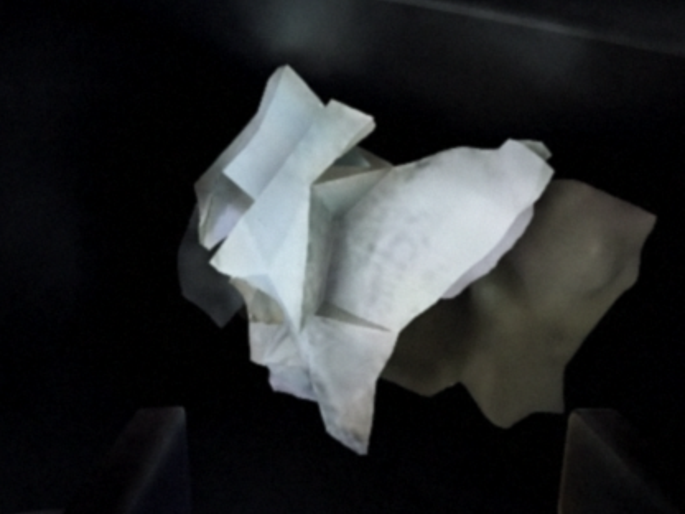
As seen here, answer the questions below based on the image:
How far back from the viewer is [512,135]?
216 millimetres

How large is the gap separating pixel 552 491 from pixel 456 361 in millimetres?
50

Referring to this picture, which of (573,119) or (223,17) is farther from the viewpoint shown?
(573,119)

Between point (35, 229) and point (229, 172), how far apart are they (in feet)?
0.160

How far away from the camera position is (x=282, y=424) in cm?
19.6

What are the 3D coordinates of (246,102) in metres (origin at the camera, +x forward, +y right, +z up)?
(0.240, -0.037, 0.058)

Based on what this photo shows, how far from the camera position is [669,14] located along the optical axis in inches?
3.52

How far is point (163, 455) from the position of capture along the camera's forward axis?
8.2cm

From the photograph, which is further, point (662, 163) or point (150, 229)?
point (150, 229)

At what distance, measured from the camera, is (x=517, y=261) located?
0.175m

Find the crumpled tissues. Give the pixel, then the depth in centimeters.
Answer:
[315,195], 13.2 centimeters

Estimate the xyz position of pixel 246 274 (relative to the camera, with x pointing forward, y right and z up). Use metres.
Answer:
(0.133, -0.021, -0.004)

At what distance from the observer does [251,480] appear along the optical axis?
0.162m

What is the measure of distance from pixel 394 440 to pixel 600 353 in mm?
78

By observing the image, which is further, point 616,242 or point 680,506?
point 616,242

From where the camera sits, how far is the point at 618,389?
19.3 cm

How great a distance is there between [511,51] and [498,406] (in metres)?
0.111

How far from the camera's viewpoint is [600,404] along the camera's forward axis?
7.86 inches
